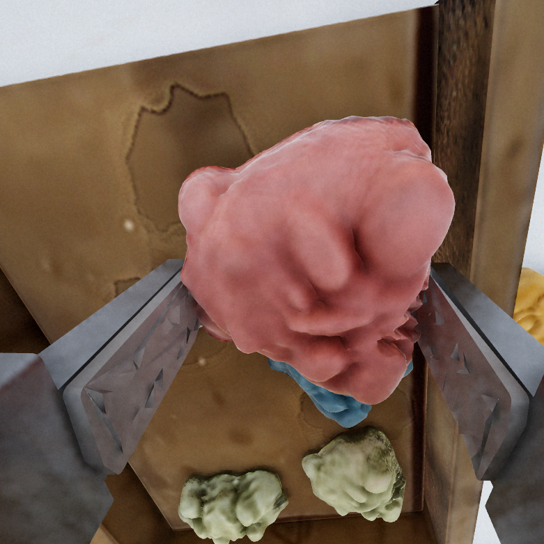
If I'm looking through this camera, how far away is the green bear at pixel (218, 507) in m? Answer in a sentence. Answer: That's 0.156 meters.
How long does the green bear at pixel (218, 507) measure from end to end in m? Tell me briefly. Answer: close to 0.055 meters
